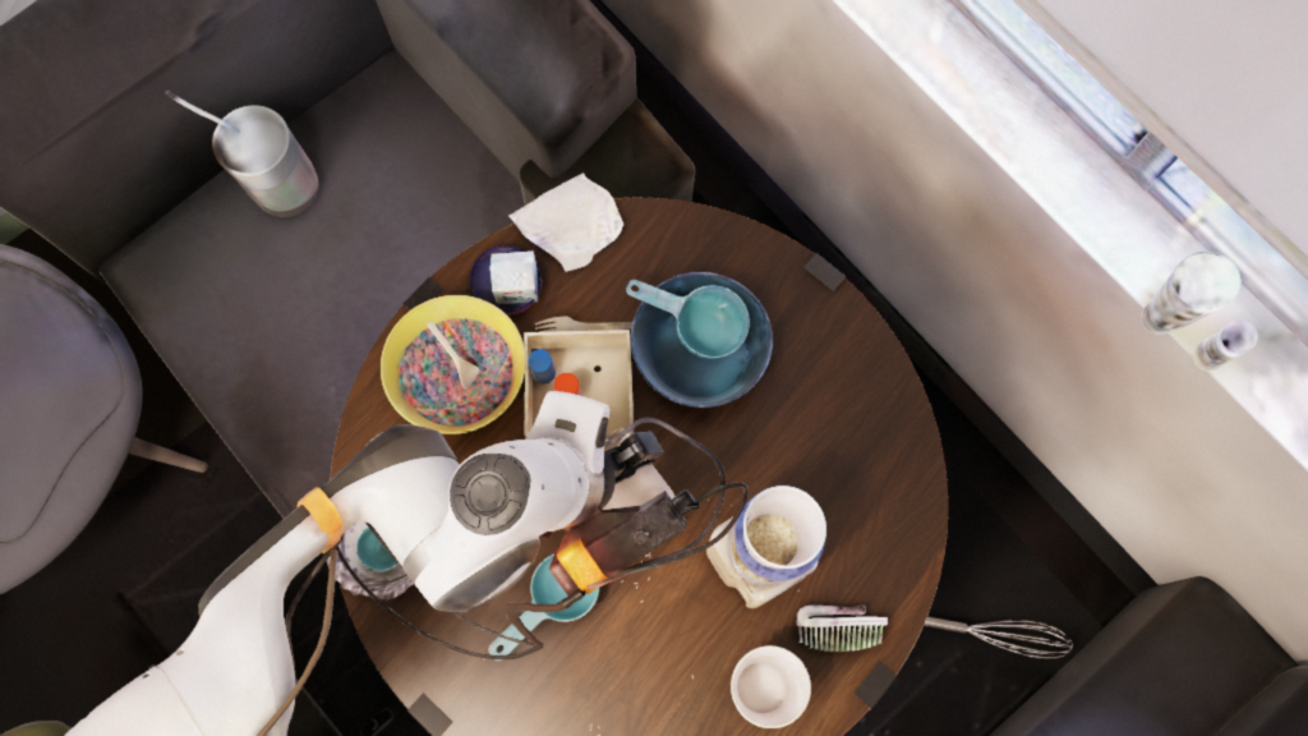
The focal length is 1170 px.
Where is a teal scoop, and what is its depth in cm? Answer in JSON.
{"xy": [708, 331], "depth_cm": 150.2}
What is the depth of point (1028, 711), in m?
2.250
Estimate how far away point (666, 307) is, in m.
1.446
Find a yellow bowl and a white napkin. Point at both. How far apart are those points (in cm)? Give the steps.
Yellow bowl: at (442, 312), depth ≈ 146.8 cm
White napkin: at (586, 205), depth ≈ 155.1 cm
Offset in the image plane ≈ 22.9 cm
Depth offset = 155.1 − 146.8 = 8.3 cm
Straight-line distance = √(offset in the image plane² + depth offset²) = √(22.9² + 8.3²) = 24.4 cm
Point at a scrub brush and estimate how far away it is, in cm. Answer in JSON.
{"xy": [813, 611], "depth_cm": 139.8}
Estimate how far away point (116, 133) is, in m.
2.044
